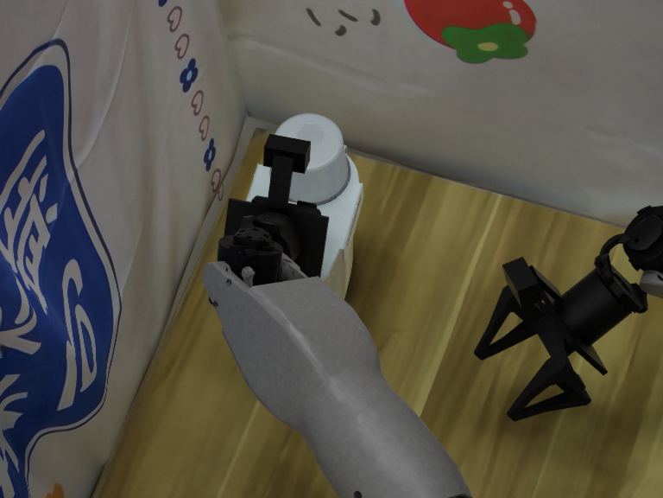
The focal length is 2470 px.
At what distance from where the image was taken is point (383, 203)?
2.78 metres

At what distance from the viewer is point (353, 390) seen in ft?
7.32

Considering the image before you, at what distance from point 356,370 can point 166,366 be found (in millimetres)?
473

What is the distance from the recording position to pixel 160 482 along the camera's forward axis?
2606 mm

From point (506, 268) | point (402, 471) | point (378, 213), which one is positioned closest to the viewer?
point (402, 471)

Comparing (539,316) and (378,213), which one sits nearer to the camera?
(539,316)

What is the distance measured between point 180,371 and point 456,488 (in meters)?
0.56

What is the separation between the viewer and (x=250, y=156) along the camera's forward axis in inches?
110.79

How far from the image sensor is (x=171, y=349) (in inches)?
105.85

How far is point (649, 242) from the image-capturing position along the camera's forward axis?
240.3 cm

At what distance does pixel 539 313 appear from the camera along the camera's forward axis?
250.6 centimetres

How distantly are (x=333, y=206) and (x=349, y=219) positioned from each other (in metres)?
0.02

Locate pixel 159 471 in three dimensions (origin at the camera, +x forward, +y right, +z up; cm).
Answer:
(261.3, -18.2, -23.5)

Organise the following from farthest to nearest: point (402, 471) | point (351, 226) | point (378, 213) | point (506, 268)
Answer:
point (378, 213) → point (351, 226) → point (506, 268) → point (402, 471)

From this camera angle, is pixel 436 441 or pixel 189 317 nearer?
pixel 436 441

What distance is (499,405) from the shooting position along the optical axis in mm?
2640

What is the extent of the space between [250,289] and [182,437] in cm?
39.4

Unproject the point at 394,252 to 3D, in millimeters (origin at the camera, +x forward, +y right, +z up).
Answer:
(2742, 69, -4)

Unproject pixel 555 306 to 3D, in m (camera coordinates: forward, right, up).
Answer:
(2.447, 0.222, -0.057)

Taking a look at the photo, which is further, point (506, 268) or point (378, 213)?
point (378, 213)

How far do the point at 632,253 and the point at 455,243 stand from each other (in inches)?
14.33

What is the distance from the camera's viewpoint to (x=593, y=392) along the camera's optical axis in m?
2.64
